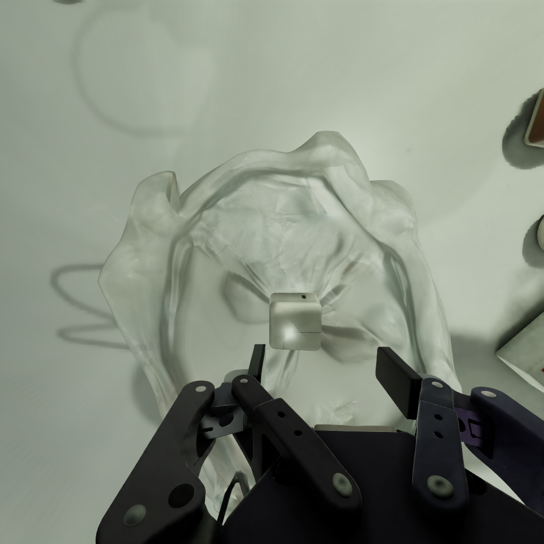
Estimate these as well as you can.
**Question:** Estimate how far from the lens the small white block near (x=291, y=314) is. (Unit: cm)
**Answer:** 19.9

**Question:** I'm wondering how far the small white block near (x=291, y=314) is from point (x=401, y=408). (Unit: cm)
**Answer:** 9.6

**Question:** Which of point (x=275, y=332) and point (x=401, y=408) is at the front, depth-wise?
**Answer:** point (x=401, y=408)

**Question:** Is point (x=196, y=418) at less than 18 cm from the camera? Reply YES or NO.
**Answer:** YES

